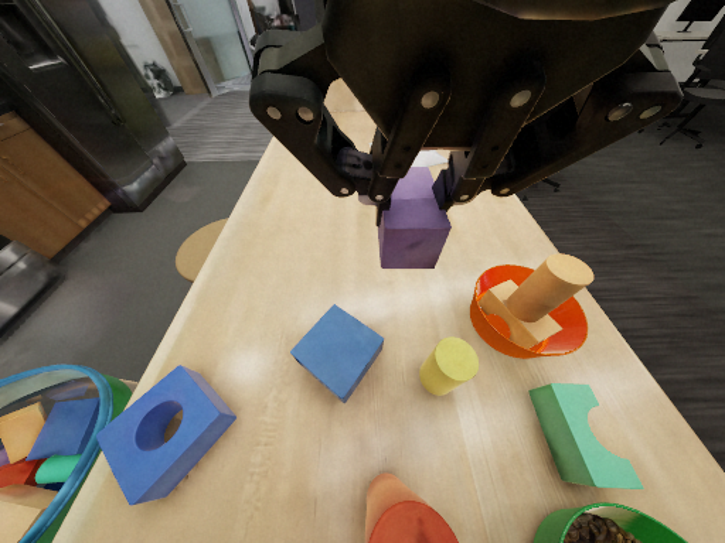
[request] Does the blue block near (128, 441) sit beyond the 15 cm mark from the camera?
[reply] Yes.
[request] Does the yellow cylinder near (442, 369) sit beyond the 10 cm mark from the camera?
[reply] Yes.
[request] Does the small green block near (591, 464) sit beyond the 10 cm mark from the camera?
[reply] Yes.
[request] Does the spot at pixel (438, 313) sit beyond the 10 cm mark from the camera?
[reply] Yes.
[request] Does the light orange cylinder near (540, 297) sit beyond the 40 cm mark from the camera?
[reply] No.
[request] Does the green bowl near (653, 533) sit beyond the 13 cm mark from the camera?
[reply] Yes.
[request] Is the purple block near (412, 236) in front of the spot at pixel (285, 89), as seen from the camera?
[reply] No.
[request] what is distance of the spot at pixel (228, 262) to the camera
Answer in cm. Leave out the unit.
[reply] 37
